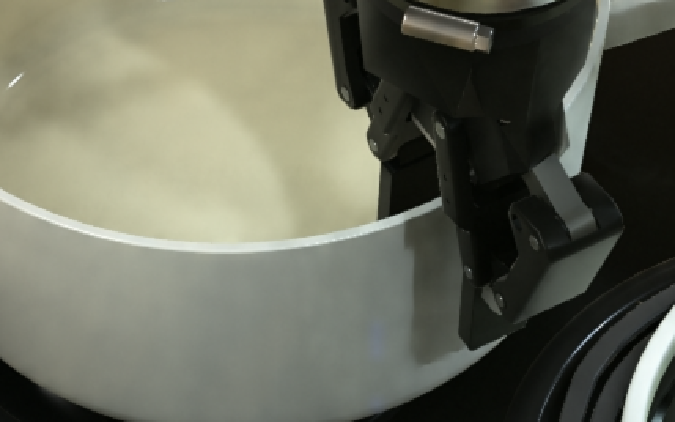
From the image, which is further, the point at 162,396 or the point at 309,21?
the point at 309,21

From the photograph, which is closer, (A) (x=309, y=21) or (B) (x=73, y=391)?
(B) (x=73, y=391)

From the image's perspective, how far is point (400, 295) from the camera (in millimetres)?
1541

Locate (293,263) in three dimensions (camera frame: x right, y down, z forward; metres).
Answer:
(-0.014, 0.016, 1.510)

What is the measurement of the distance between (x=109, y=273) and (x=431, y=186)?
10.7 cm

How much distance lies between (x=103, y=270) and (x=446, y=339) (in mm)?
124

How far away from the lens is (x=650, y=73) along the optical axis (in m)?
1.731

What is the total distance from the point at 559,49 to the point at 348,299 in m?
0.154

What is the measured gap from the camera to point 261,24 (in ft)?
5.665

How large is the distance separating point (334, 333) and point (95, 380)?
0.085 metres

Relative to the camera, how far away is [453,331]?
1575 millimetres

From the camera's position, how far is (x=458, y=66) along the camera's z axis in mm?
1409

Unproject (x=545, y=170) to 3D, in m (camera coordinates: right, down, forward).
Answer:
(0.062, -0.012, 1.438)

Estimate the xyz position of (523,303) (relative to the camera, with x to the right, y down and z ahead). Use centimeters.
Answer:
(5.6, 2.8, 146.1)

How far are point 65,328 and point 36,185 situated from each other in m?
0.124

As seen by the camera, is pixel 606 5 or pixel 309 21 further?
pixel 309 21

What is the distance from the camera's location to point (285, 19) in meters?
1.728

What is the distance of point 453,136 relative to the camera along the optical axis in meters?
1.451

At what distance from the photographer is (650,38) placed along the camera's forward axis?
5.720ft

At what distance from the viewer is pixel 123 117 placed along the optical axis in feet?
5.559

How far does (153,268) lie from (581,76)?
155 mm
